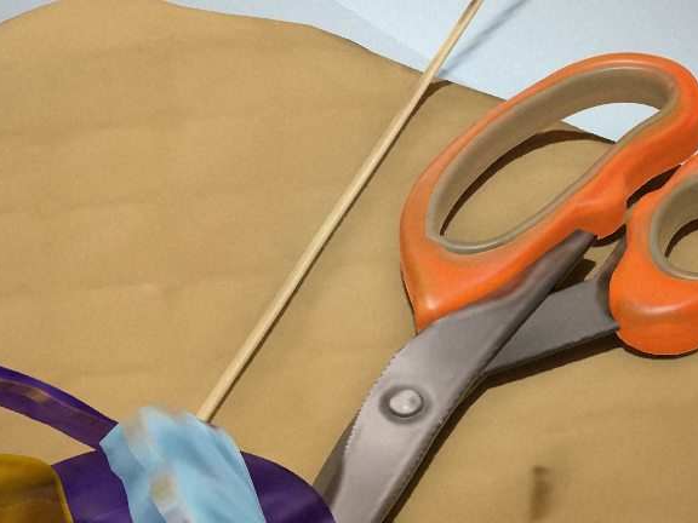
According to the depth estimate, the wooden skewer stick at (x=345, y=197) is sixty-four centimetres from the camera.
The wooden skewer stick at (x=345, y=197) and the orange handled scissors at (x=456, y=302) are five centimetres apart.
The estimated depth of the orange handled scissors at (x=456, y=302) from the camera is sixty-one centimetres.
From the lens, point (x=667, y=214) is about sixty-two centimetres away.
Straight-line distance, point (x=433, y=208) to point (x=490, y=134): three centimetres.
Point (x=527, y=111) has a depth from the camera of sixty-five centimetres.
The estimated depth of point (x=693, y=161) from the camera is sixty-three centimetres.
